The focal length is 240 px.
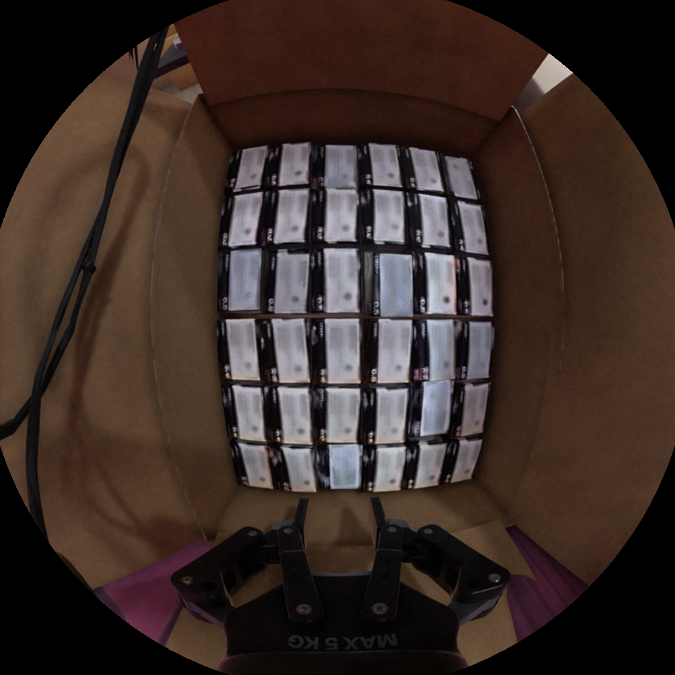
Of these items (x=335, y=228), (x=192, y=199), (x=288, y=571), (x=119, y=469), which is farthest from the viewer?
(x=335, y=228)

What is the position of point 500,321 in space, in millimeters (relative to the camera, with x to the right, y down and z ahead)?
(144, -14, 183)

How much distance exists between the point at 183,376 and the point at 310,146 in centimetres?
21.3

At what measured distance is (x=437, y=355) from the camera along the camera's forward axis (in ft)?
0.60

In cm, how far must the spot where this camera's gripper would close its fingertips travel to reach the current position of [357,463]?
5.2

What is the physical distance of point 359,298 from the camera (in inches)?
7.08

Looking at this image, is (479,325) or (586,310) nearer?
(586,310)

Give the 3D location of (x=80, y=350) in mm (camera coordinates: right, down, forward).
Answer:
(-131, 7, 75)

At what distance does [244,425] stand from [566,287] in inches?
10.32

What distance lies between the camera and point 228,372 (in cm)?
18.4

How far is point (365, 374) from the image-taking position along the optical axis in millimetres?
184

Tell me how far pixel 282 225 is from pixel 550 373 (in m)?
0.23

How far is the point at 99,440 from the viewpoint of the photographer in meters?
0.08

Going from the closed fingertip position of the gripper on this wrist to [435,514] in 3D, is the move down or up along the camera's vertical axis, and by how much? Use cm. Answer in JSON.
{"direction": "down", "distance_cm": 3.2}

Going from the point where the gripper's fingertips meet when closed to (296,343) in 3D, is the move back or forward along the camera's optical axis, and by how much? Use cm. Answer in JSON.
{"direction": "forward", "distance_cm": 4.0}

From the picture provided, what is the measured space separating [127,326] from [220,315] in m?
0.10

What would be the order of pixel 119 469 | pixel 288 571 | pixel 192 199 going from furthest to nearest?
1. pixel 192 199
2. pixel 119 469
3. pixel 288 571

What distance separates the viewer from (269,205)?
174 millimetres

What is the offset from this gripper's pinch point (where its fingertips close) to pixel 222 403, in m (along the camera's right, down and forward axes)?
(-0.102, -0.063, 0.049)

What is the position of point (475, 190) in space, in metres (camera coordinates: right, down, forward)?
(0.128, -0.137, 0.173)

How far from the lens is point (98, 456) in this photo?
0.08 meters

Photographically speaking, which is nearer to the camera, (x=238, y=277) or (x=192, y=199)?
(x=192, y=199)

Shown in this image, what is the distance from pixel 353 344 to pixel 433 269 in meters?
0.09

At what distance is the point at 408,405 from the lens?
186 millimetres

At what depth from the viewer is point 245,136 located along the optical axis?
0.16m

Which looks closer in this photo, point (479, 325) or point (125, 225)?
point (125, 225)

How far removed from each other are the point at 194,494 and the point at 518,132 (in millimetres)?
360
